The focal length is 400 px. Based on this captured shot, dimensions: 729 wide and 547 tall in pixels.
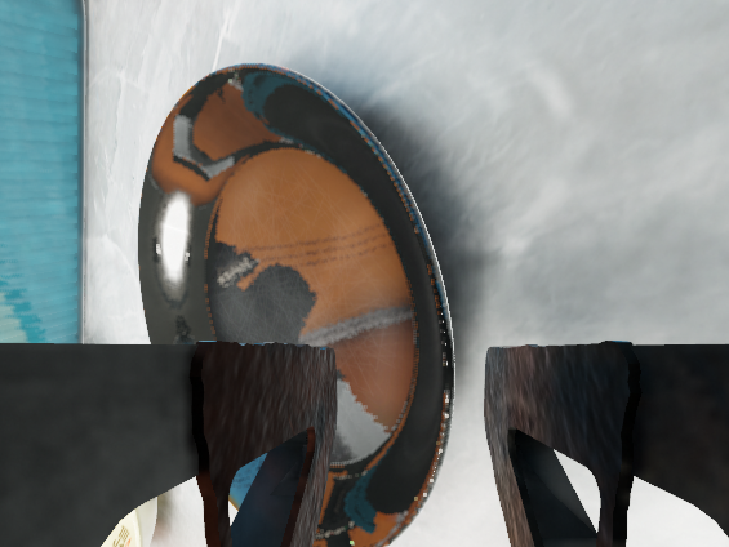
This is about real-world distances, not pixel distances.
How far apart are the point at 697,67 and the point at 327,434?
9.1 cm

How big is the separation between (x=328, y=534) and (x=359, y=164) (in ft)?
0.356

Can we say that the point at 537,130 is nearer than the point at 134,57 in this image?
Yes

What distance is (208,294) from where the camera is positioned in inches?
6.95

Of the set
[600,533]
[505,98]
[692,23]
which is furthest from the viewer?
[505,98]

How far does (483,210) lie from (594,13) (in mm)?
43

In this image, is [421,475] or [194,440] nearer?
[194,440]

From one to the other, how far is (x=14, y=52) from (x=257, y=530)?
25.9 cm

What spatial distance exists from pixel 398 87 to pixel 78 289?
28.5 cm

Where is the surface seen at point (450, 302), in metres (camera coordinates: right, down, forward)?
(0.024, 0.008, 0.104)

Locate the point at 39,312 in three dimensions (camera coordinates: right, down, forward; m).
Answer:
(-0.207, 0.026, 0.284)

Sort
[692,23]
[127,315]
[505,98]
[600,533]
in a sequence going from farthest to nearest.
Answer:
[127,315]
[505,98]
[692,23]
[600,533]

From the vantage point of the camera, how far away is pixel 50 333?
0.298m

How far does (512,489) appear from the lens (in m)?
0.058

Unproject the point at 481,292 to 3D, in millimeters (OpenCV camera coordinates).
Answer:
(30, 5, 97)

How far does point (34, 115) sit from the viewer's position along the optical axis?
23.1 centimetres

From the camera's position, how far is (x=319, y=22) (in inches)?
4.76

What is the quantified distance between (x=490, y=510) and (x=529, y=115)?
100mm

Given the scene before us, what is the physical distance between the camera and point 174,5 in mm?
172

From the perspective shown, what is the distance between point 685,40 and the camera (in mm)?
64

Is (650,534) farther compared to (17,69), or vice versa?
(17,69)

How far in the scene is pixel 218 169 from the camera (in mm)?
152

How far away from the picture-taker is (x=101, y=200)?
0.259 meters
